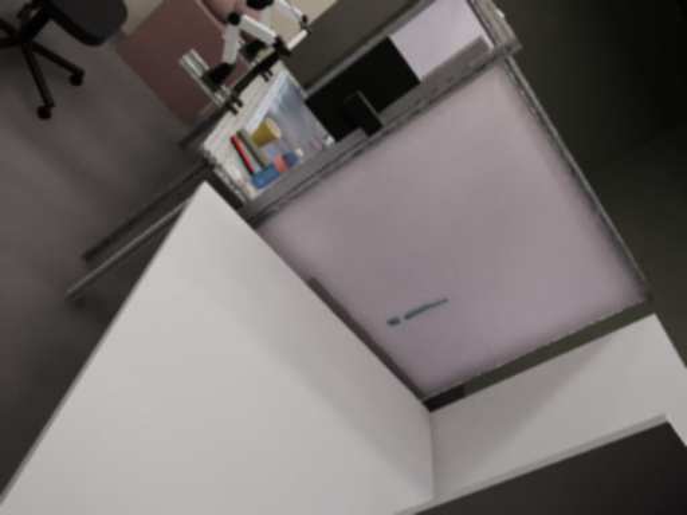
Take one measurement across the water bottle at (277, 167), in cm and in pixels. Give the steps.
Real size ≈ 21.6 cm
Edges: (253, 184), (301, 151)
Apparent size = sqrt((301 - 253)^2 + (184 - 151)^2) = 58 px
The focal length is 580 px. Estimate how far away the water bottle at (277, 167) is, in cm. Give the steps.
Distance = focal length * real size / apparent size = 580 * 21.6 / 58 = 216.0 cm
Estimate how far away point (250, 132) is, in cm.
230.3
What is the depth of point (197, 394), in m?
1.390
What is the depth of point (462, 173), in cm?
190.3
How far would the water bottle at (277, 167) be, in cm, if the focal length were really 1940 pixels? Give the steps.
Distance = focal length * real size / apparent size = 1940 * 21.6 / 58 = 722.5 cm
